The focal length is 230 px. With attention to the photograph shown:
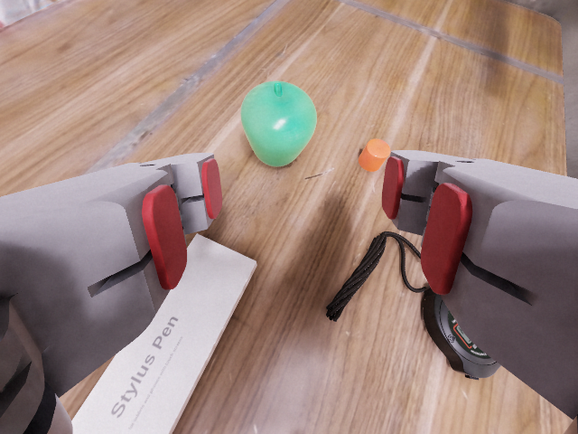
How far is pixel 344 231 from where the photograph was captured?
0.755 feet

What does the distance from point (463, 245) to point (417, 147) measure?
0.273 metres

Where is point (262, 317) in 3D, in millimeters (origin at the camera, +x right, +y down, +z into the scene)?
(-22, 84, 191)

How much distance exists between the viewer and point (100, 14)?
338mm

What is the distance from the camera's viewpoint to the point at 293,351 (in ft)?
0.600

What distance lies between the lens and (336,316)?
18.8 cm

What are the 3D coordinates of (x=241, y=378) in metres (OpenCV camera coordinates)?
(-0.036, 0.121, 0.172)

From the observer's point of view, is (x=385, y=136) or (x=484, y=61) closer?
(x=385, y=136)

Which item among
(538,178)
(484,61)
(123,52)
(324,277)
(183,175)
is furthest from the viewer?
(484,61)

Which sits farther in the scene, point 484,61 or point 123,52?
point 484,61

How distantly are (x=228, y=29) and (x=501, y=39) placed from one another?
0.481 meters

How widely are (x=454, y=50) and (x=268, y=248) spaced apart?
0.461 m

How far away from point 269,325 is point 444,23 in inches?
22.82

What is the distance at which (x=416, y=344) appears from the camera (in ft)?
0.633

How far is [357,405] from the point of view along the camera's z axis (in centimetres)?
17.2

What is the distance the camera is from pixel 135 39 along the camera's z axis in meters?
0.322

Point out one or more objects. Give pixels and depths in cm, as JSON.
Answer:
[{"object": "orange cap", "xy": [377, 153], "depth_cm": 24.4}, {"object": "green apple", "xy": [272, 140], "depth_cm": 19.5}]

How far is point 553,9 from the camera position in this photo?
46.2cm
